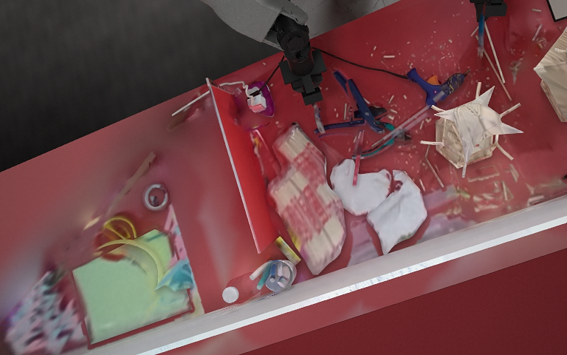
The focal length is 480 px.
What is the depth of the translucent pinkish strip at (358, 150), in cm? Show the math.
True span ~ 14.7 cm
Edges: (354, 186), (361, 129)
Span in pixels = sqrt((361 - 354)**2 + (186 - 129)**2) = 57 px
Distance = focal length * true span / span in pixels = 480 * 14.7 / 57 = 123.8 cm
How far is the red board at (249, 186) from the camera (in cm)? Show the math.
True span ~ 42.7 cm
Edges: (218, 85), (267, 246)
Span in pixels = sqrt((267 - 218)**2 + (246 - 85)**2) = 168 px
Distance = focal length * true span / span in pixels = 480 * 42.7 / 168 = 122.0 cm
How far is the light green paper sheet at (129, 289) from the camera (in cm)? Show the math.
True span ~ 22.6 cm
Edges: (115, 248), (142, 326)
Span in pixels = sqrt((142 - 115)**2 + (326 - 248)**2) = 83 px
Distance = focal length * true span / span in pixels = 480 * 22.6 / 83 = 130.7 cm
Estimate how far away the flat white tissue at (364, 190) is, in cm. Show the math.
True span ~ 14.7 cm
Edges: (330, 181), (387, 196)
Span in pixels = sqrt((387 - 330)**2 + (196 - 181)**2) = 59 px
Distance = focal length * true span / span in pixels = 480 * 14.7 / 59 = 119.6 cm
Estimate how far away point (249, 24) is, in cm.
97.1
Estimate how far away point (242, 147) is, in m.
1.23
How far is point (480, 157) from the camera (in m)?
1.16
